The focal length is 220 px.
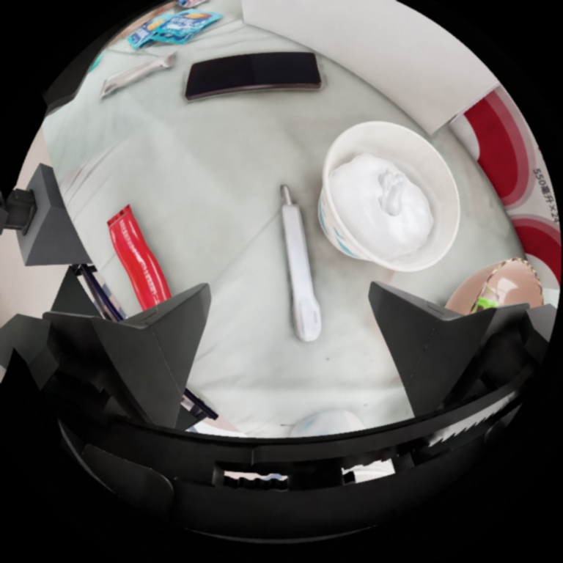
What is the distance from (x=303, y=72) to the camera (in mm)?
177

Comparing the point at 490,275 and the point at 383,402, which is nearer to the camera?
the point at 490,275

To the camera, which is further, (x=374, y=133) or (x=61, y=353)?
(x=374, y=133)

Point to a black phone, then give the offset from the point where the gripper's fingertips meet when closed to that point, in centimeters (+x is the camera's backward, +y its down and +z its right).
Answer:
(295, 65), offset (-6.3, -26.7, 1.2)

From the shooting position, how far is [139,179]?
19.7cm

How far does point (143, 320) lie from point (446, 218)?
0.204 m

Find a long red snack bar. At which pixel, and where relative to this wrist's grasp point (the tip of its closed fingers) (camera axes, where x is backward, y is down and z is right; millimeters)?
(122, 226), offset (-69, -62, -170)

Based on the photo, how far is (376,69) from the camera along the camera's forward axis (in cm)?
15.8

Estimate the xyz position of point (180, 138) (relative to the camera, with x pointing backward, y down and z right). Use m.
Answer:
(-0.194, -0.160, -0.113)

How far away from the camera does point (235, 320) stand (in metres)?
0.210

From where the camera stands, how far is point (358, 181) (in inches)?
5.74

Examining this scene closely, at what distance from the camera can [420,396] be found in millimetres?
67

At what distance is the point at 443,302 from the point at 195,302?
259 millimetres

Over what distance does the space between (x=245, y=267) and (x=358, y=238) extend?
0.349 ft

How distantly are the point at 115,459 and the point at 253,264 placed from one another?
0.646 feet

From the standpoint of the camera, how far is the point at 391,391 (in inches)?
8.62

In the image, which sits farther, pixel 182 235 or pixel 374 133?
pixel 182 235

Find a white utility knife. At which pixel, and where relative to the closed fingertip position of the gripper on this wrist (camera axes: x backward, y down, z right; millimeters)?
(294,227), offset (-81, -54, 6)

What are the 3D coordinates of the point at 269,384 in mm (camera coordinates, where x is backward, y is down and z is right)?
(-216, 109, -13)

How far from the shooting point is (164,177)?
0.647 ft
